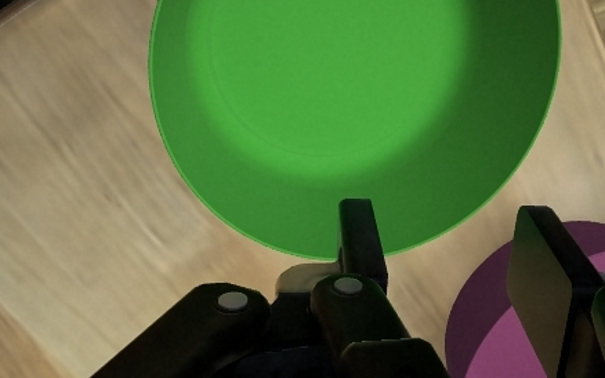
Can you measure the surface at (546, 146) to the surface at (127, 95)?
15.6 cm
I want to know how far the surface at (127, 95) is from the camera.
26.1 cm
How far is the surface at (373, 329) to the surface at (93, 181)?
18.0 cm
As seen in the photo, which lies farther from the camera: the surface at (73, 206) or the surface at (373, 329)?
the surface at (73, 206)
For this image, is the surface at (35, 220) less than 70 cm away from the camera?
yes
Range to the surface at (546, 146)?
29.6 cm
